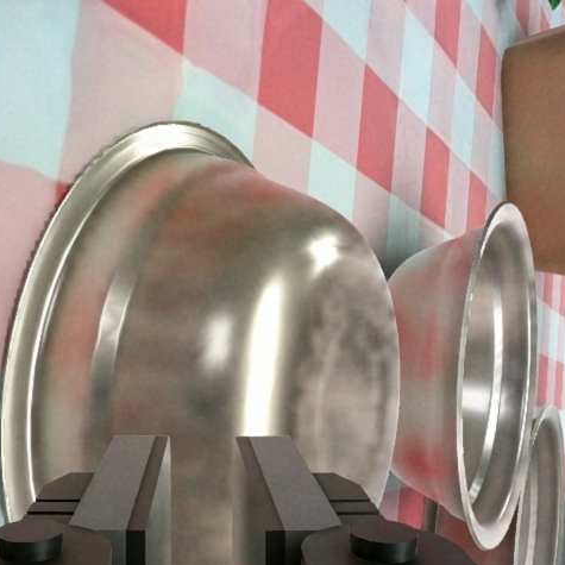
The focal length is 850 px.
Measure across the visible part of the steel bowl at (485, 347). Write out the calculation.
Actual size ≈ 10.1 cm
Opposite edges: (460, 235), (466, 522)
Size in pixels = √((466 - 460)² + (522 - 235)²) = 287 px
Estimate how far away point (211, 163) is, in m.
0.197
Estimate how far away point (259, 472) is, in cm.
8.7
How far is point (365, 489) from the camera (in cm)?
20.1
